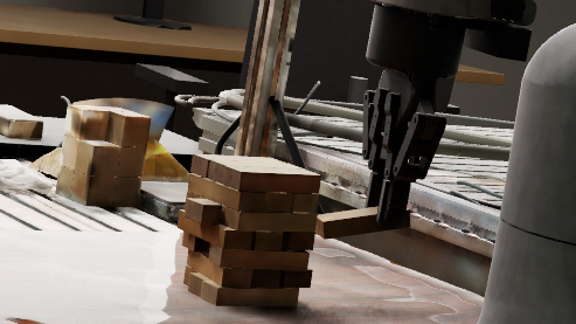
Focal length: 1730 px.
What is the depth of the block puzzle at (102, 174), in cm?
170.9
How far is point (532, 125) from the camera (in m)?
0.785
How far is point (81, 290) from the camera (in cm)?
131.2
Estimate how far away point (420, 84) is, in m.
1.360
